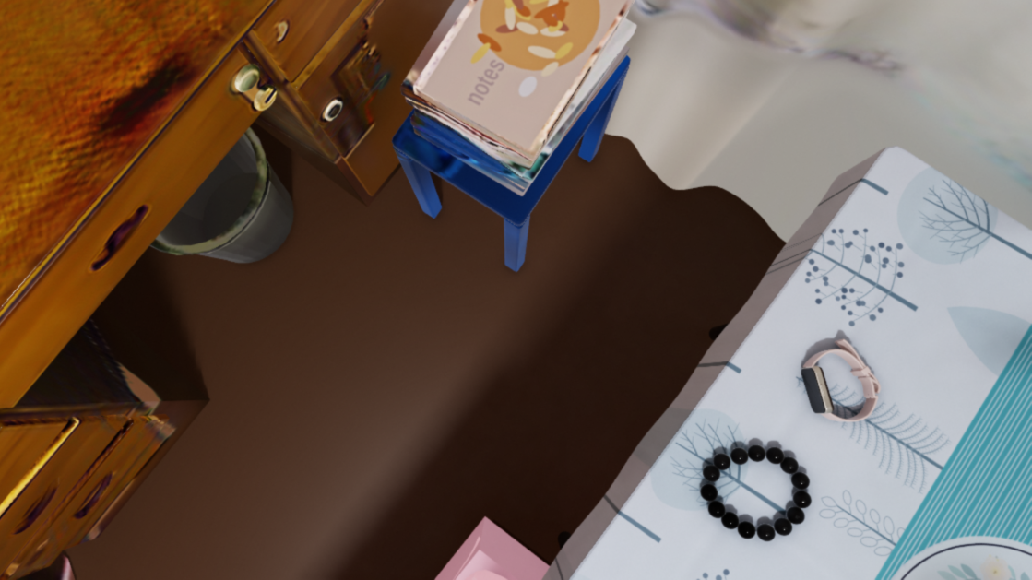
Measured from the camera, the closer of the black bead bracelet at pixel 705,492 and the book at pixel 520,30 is the black bead bracelet.
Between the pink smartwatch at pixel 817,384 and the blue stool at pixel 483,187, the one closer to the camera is the pink smartwatch.
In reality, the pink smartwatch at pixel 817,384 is 6.2 centimetres wide.
